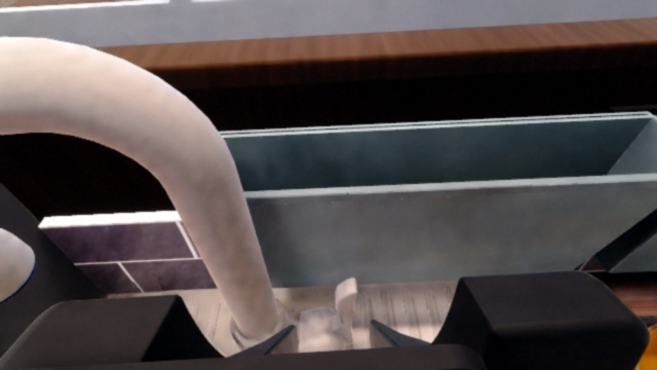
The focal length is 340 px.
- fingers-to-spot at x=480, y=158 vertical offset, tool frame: Up: 47 mm.
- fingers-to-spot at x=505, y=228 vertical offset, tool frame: Up: 17 mm.
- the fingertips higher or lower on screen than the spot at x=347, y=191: Lower.
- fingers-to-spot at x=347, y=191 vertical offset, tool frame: Up: 52 mm.
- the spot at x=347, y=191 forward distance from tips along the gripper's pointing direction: 34 mm.
